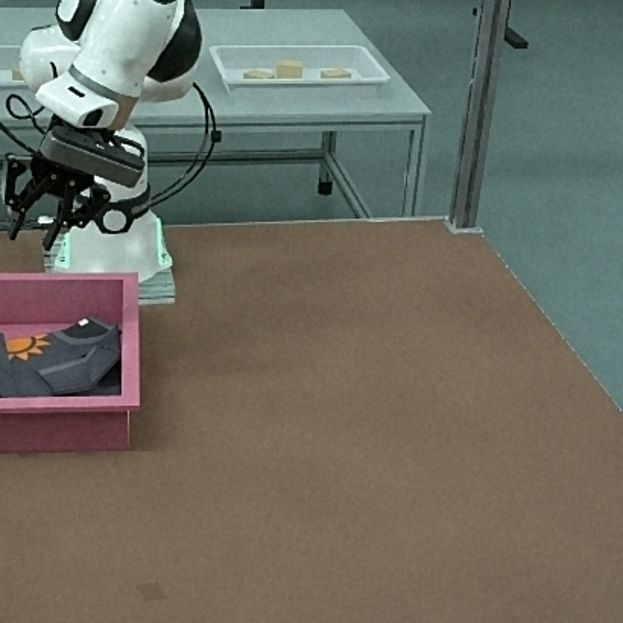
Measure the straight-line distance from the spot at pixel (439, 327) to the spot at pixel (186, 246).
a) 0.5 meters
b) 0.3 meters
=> a) 0.5 meters
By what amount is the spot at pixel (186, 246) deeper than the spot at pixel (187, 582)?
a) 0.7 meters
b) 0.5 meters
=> a) 0.7 meters
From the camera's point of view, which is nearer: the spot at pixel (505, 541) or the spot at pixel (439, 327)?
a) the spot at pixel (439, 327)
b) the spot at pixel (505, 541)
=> b) the spot at pixel (505, 541)
